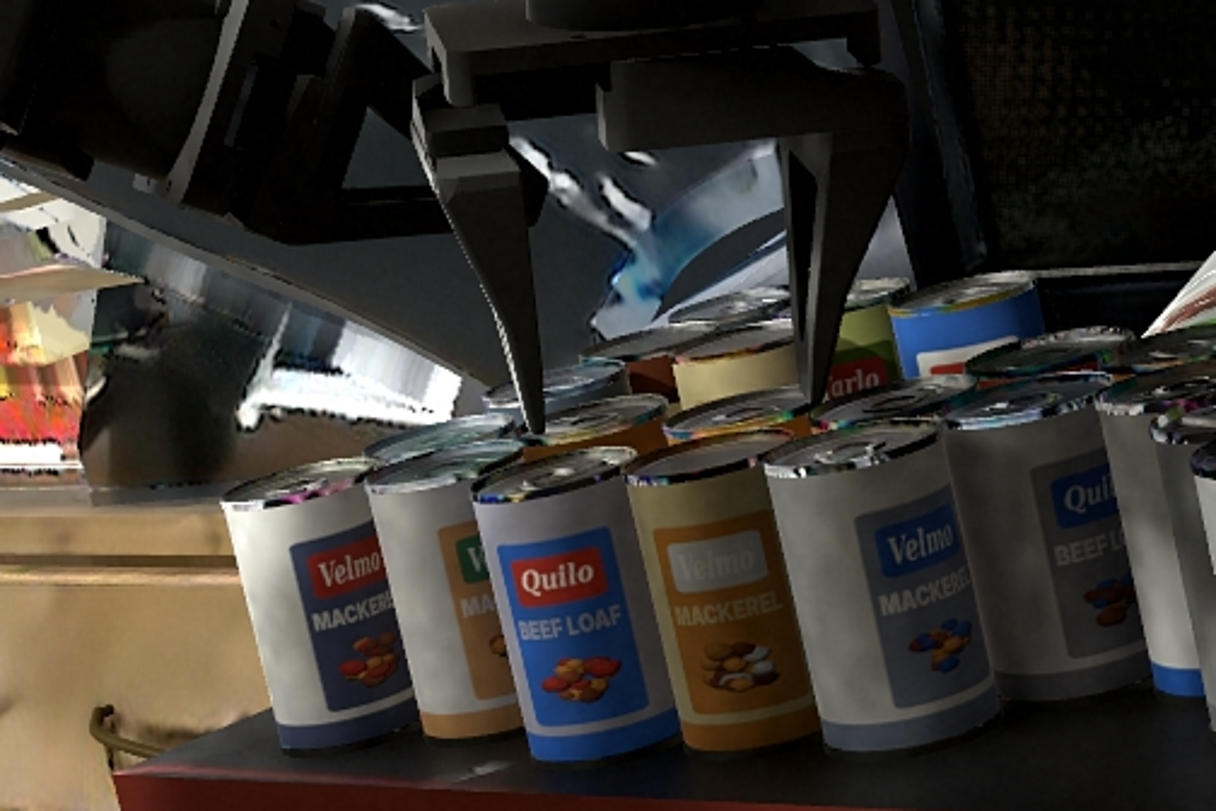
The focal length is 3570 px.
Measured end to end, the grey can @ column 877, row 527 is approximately 10.2 centimeters.
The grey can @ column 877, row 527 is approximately 5.1 centimeters in width.
